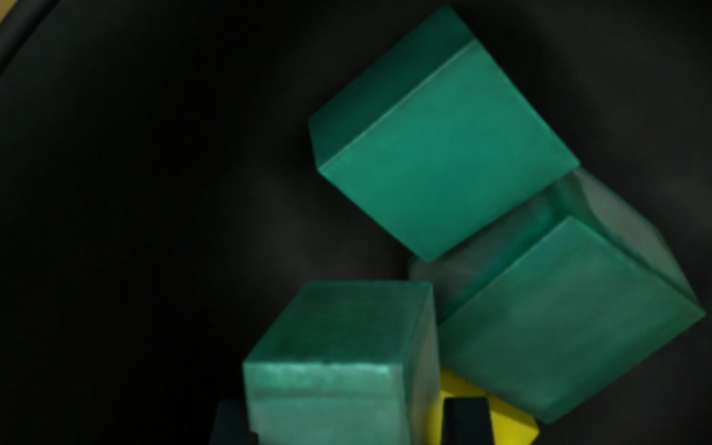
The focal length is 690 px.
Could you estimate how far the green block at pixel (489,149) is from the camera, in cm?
11.5 cm
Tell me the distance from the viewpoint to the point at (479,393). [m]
0.138 m
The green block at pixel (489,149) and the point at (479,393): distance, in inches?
2.1 in
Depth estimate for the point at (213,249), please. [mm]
140 mm
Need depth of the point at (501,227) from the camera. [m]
0.128 m
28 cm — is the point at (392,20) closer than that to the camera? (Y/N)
Y
